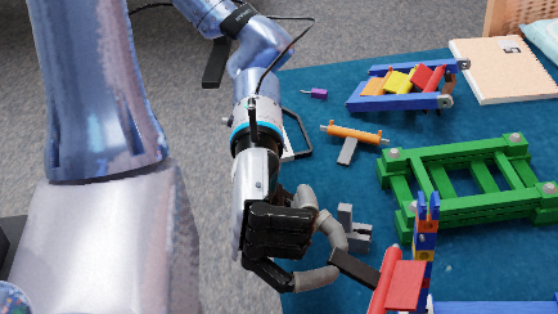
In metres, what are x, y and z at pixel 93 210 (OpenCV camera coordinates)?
(-0.145, 0.041, 0.472)

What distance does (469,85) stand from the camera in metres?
1.078

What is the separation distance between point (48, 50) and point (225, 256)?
51.35 inches

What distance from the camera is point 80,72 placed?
498 millimetres

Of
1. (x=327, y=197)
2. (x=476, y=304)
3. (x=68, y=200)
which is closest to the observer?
(x=68, y=200)

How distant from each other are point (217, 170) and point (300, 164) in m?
1.117

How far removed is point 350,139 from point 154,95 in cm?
159.7

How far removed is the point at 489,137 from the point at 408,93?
0.154 m

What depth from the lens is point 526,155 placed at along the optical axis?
0.879 metres

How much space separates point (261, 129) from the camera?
24.31 inches

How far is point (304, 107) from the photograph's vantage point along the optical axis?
106.3 cm

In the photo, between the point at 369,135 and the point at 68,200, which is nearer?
the point at 68,200

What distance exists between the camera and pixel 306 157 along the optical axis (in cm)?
95.8

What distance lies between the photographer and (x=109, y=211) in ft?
1.547

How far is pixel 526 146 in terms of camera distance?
34.14 inches

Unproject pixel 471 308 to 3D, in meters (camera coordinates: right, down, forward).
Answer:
(0.228, 0.179, 0.692)

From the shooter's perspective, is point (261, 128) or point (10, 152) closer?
point (261, 128)
